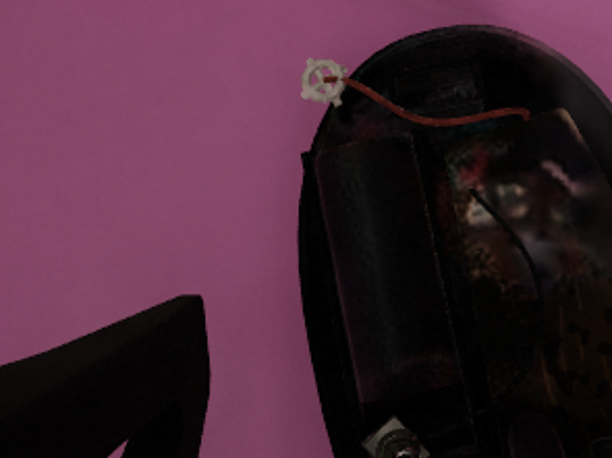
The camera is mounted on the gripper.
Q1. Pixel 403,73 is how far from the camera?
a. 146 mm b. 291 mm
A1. a.

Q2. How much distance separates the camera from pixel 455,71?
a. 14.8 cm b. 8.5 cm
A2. a.

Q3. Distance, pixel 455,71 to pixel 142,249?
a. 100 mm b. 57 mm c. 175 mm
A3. b.

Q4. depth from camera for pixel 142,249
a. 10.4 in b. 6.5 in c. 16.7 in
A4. b.

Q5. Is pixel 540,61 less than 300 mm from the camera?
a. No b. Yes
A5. b.

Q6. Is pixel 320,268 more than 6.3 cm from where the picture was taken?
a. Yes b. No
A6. a.

